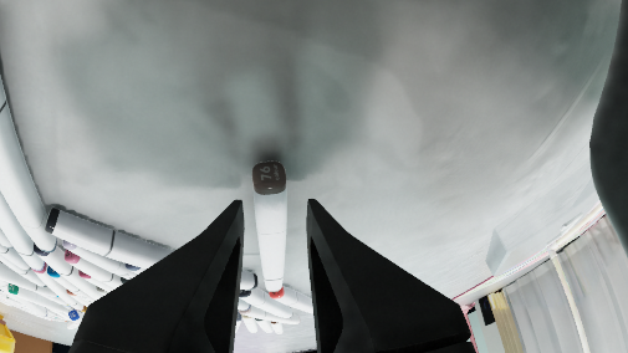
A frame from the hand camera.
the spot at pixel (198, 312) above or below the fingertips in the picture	below
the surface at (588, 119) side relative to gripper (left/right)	right
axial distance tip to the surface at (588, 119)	4 cm
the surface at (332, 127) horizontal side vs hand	right
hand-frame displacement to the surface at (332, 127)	2 cm to the right, then 3 cm up, then 1 cm forward
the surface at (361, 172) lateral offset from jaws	4 cm to the right
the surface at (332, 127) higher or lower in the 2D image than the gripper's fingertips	higher
